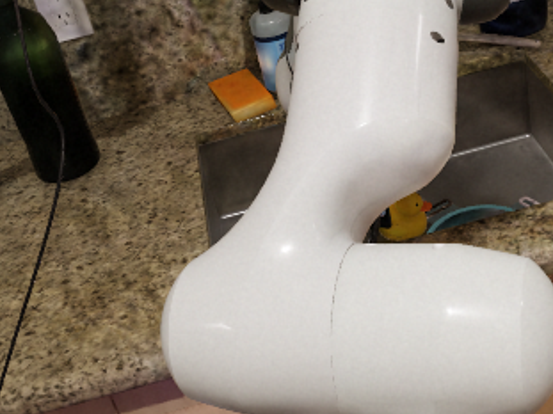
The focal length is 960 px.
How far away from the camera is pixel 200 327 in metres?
0.58

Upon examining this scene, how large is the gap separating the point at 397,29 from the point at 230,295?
19.4cm

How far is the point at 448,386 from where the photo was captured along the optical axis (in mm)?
529

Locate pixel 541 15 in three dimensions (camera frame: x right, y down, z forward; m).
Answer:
(0.410, -0.297, 1.461)

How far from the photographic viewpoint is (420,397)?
53.8 centimetres

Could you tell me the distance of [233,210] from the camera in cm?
153.2

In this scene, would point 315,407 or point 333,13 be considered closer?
point 315,407

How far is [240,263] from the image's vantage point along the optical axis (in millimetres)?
581

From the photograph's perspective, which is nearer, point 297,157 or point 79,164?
point 297,157

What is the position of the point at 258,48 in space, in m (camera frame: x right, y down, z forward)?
(-0.027, -0.242, 1.470)

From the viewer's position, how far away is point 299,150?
592mm

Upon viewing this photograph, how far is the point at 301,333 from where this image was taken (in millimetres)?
553

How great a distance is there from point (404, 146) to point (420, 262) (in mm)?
75

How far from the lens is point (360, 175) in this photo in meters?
0.59

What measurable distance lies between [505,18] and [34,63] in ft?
2.29

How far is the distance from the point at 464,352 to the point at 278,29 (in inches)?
38.84

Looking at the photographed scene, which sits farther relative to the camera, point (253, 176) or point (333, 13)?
point (253, 176)
